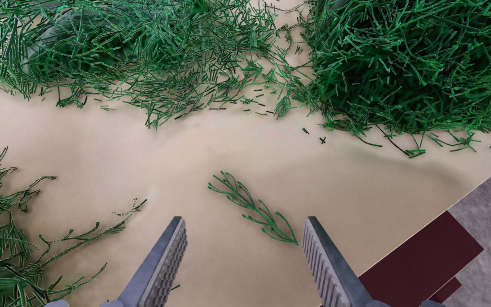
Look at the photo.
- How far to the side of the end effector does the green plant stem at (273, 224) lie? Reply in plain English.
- For the green plant stem at (273, 224): 1.1 in to the right.
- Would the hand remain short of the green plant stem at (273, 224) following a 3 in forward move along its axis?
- nope
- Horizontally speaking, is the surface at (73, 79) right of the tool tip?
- nope
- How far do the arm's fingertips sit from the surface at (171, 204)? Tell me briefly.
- Around 4.4 in to the surface at (171, 204).
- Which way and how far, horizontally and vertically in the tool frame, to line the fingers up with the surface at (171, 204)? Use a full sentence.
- It's 3.2 in to the left and 1.2 in down in the gripper's frame.
